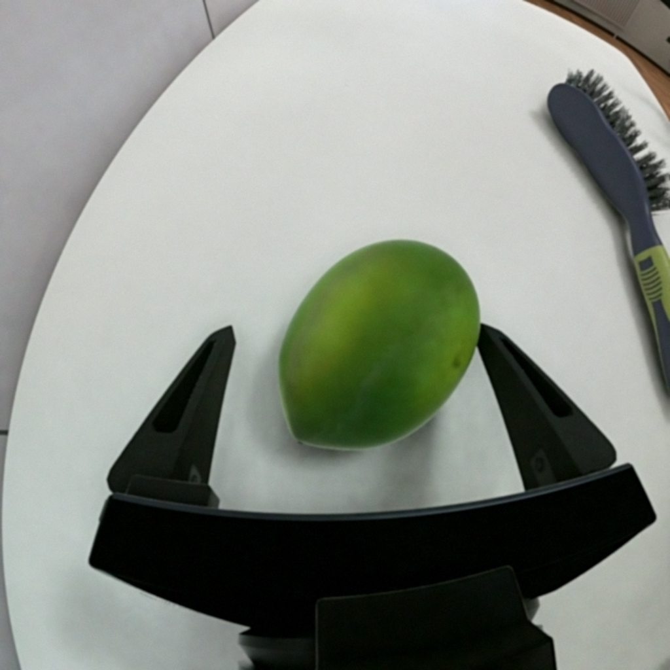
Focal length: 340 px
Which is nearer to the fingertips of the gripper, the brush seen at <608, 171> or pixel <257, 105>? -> pixel <257, 105>
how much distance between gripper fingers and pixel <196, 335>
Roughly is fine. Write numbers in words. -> three inches
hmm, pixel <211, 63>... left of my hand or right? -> left
